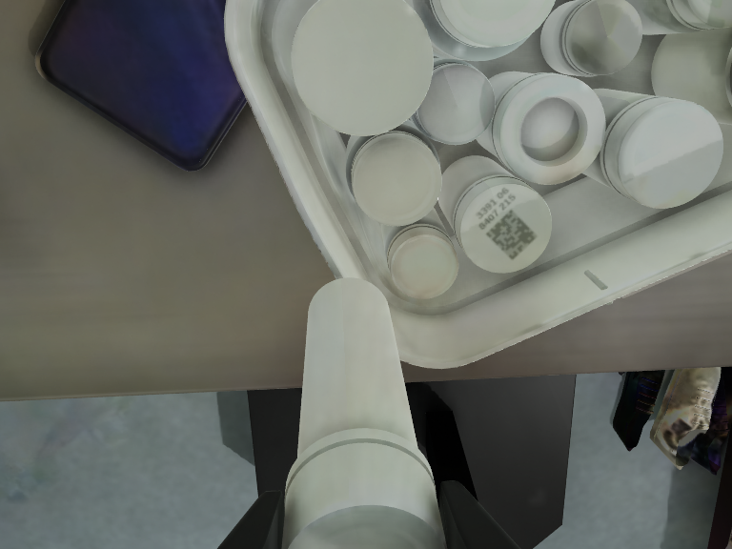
Compute the norm of the vector from the spot at (718,227) to the white medicine bottle at (578,42). (in cm) A rough figure will do.
Answer:
8
Any idea how far the spot at (193,302) is from the spot at (731,27), in cm? A rough figure will do.
Answer:
24
What's the depth of the spot at (46,287) in this frame, in cm? A rough figure will do.
Answer:
29
The white medicine bottle at (578,42) is how far from the camera, in cm? A rough figure will do.
Answer:
22
Tell me the distance from the viewpoint to the spot at (162,235). (in cm) A rough figure will do.
Answer:
28
Could you check which is nearer to the camera, the spot at (193,302) or the spot at (731,27)?
Answer:
spot at (731,27)
How far off is the spot at (389,22) from whoever took this picture, in cm? A rough figure will do.
Answer:
18
Need depth of the spot at (441,30) from the camera. (in cm) A rough figure will do.
Answer:
20
